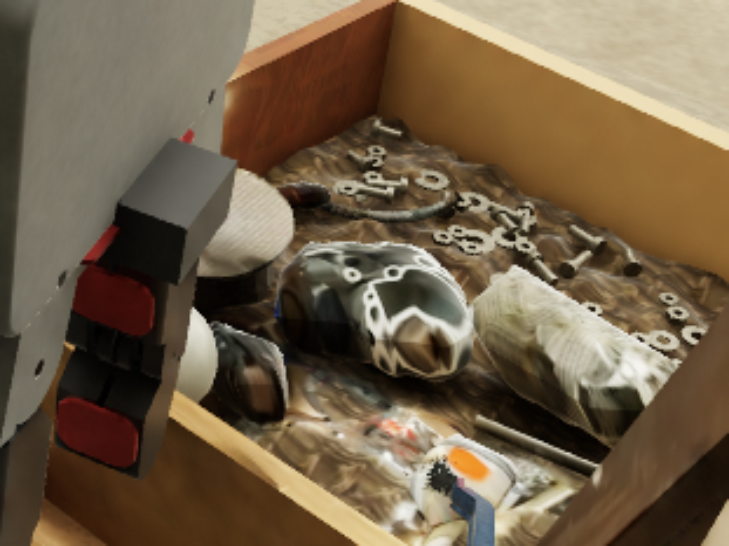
Query: Guess how far the mottled grey cylinder at column 591, row 352 is from the lens. No need to be exact.
Result: about 81 centimetres
Query: What distance separates the small white bottle at column 477, row 476 from the camera? No need to be exact.
Result: about 78 centimetres
Query: How far are the small white bottle at column 477, row 476 and the mottled grey cylinder at column 591, row 352 from each other? No need to be exact.
Result: about 9 centimetres
